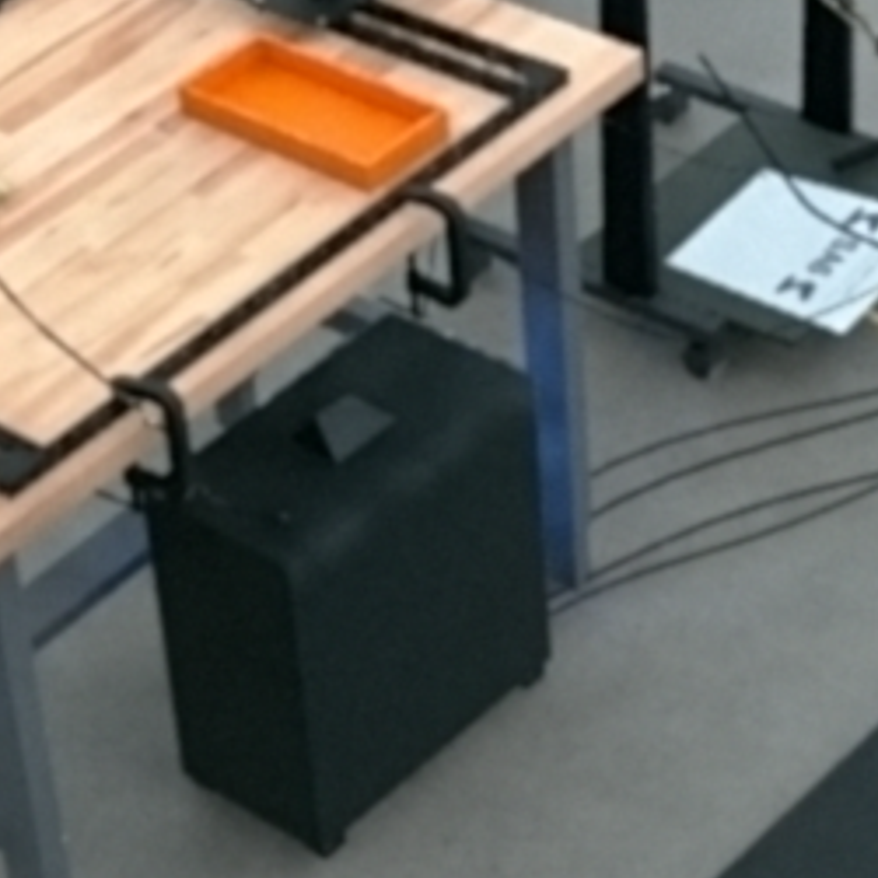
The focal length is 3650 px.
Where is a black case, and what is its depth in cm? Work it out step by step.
Position in the image: (260, 690)
Edges: (175, 725), (538, 417)
Size in pixels = √((538 - 175)² + (725 - 417)²) = 476 px
Actual size ≈ 61.0 cm
Distance from the camera = focal length × actual size / size in pixels = 3650 × 61.0 / 476 = 467.8 cm
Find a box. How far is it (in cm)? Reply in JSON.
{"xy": [278, 106], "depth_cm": 453.6}
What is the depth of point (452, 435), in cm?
452.7
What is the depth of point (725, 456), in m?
5.24
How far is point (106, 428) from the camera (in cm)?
403.3
